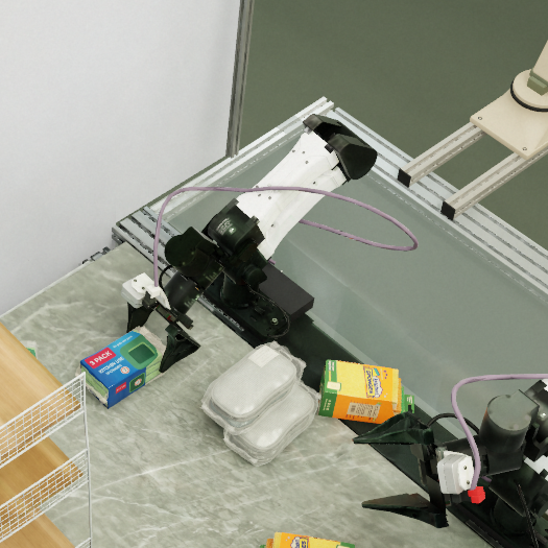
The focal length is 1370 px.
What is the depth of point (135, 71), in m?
2.352
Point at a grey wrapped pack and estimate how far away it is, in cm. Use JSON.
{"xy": [252, 446], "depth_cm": 220.4}
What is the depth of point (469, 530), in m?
2.172
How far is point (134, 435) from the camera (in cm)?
227.6
